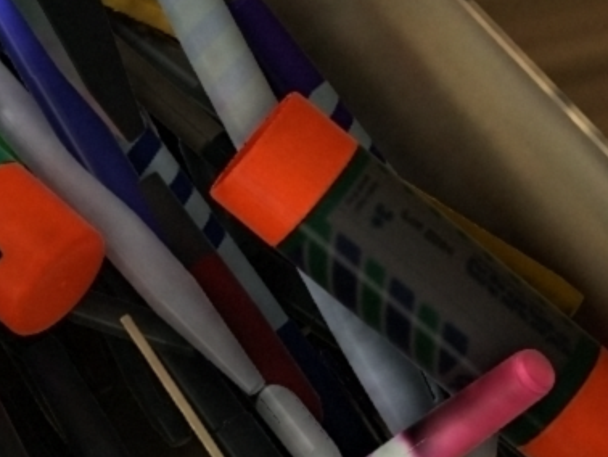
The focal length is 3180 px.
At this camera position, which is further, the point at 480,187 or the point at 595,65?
the point at 595,65

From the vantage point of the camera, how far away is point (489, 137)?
616 millimetres

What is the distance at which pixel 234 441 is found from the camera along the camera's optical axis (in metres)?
0.620

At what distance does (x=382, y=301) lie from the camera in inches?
23.81

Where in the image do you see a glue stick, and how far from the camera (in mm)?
[468, 312], 604 mm

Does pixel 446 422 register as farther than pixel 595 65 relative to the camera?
No

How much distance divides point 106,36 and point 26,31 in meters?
0.068

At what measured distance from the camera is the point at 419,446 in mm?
605

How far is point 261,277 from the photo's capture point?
654 mm

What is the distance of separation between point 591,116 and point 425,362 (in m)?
0.113

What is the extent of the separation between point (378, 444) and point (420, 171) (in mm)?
57

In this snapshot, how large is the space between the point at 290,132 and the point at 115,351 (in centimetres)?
8.0

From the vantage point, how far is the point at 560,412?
0.607 m

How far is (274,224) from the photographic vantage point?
23.78 inches

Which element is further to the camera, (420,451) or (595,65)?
(595,65)

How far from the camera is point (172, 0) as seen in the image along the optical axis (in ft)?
2.059

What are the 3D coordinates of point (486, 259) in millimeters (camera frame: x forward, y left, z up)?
(610, -35, -6)

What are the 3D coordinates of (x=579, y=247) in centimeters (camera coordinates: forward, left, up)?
(61.4, -5.3, -0.4)
